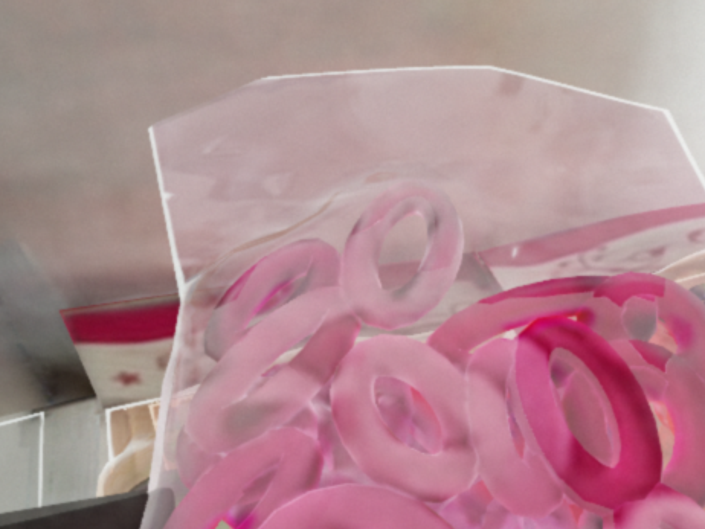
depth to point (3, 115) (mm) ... 145
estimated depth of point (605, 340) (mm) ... 78
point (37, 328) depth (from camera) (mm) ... 187
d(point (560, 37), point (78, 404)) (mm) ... 178
